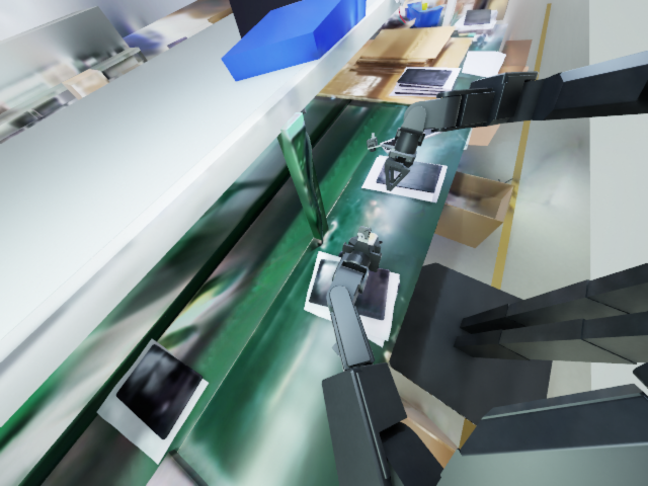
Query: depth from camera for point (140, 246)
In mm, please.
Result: About 250 millimetres.
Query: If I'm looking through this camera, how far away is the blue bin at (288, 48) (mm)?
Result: About 391 millimetres.
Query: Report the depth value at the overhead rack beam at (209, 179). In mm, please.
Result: About 296 millimetres.
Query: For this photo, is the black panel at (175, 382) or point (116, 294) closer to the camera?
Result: Point (116, 294).
